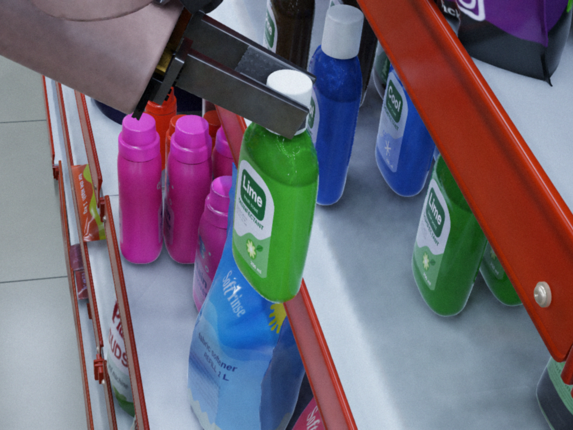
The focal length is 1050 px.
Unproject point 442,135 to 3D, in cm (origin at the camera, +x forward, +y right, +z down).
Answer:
(51.4, 7.6, -3.9)

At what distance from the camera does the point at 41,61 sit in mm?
612

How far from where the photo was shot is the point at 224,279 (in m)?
1.061

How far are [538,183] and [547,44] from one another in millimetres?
95

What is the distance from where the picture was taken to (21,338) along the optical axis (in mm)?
2161

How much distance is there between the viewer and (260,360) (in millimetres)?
1014

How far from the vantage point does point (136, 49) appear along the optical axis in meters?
0.613

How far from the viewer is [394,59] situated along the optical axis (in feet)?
1.872

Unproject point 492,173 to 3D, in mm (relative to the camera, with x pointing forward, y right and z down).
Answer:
(463, 91, -18)

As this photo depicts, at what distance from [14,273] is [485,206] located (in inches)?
77.00

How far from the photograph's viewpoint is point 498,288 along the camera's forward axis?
0.842 meters

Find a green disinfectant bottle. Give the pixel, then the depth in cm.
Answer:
(283,167), 69.6 cm

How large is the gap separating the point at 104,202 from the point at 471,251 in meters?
0.736

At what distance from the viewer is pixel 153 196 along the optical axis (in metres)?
1.259

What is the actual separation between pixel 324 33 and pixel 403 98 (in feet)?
0.307

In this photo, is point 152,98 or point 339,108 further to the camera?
point 339,108

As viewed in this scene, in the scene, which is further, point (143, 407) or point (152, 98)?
point (143, 407)
